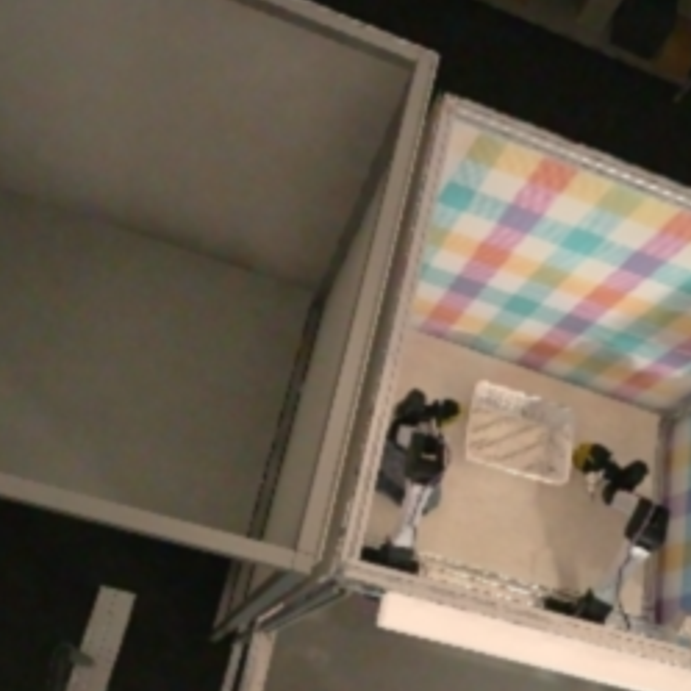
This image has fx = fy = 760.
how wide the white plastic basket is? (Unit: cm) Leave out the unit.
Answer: 34
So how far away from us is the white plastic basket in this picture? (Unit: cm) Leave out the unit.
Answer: 243
